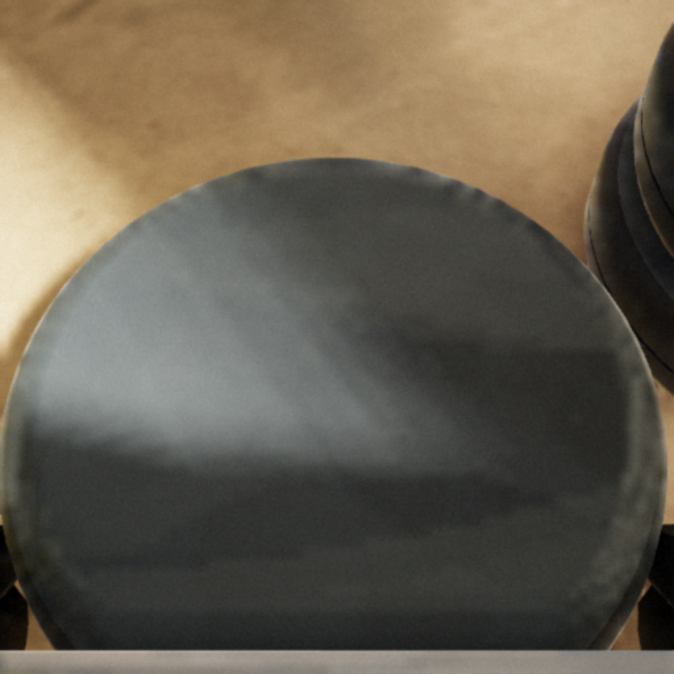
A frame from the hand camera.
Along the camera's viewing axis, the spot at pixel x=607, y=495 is 9 cm out.
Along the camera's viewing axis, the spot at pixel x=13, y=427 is 9 cm out.
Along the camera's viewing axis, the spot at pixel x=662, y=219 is 11 cm out.
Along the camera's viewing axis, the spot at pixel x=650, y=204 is 11 cm out.
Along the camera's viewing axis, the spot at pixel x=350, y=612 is 8 cm out.
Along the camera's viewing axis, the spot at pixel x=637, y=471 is 9 cm out.
